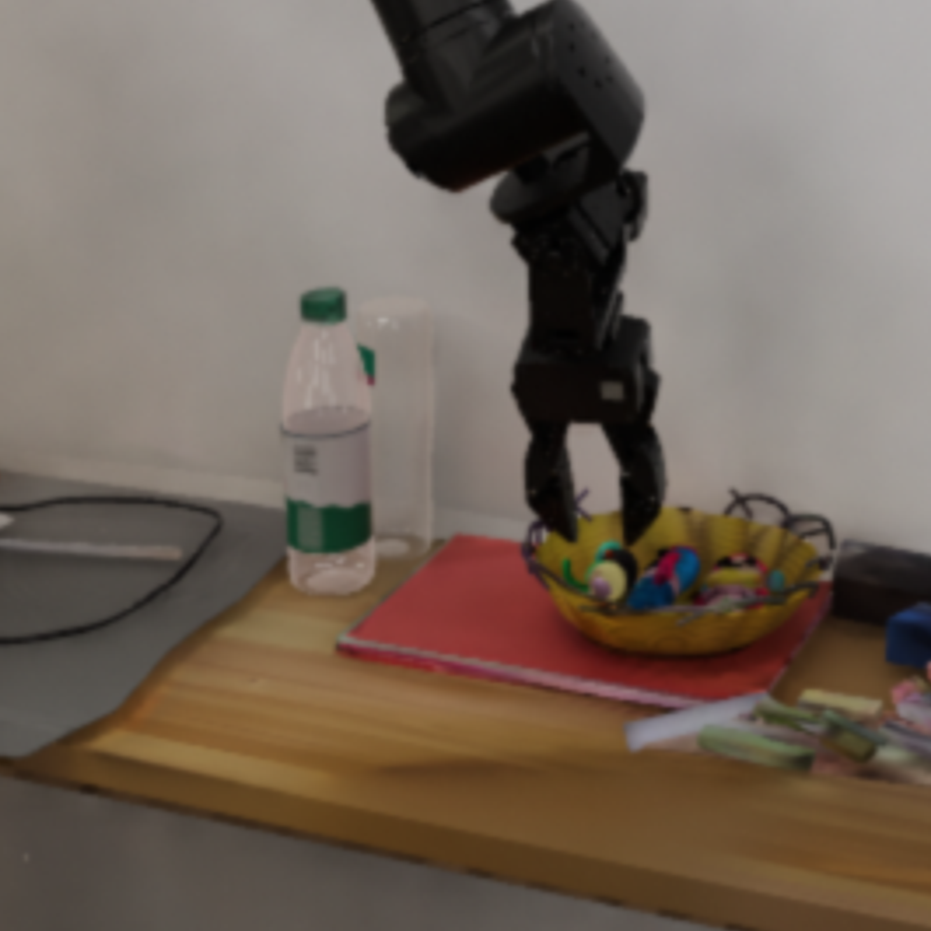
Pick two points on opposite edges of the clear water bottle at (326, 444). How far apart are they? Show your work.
Physical size ≈ 20.2 cm
Edges: (323, 325), (330, 594)
Size in the image = sqrt((330 - 323)^2 + (594 - 325)^2) = 269 px
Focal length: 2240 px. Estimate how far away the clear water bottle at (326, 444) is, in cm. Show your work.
Depth = focal length * physical size / size in the image = 2240 * 20.2 / 269 = 168.2 cm
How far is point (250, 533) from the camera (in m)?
1.77
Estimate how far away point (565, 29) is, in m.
1.27
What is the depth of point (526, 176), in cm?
134.3
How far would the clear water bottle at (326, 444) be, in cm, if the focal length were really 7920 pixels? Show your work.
Depth = focal length * physical size / size in the image = 7920 * 20.2 / 269 = 594.7 cm
